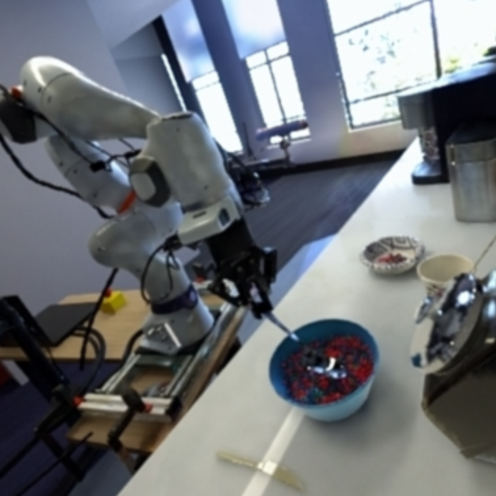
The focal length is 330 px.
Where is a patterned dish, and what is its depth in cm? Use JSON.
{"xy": [395, 242], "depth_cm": 84.3}
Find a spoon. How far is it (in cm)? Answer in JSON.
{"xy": [323, 368], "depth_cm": 49.6}
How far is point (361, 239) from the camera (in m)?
0.96
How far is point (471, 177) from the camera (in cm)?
81.5
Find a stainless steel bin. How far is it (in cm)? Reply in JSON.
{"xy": [476, 196], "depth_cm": 82.8}
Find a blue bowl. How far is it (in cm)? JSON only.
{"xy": [323, 331], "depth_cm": 59.2}
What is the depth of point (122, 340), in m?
1.10
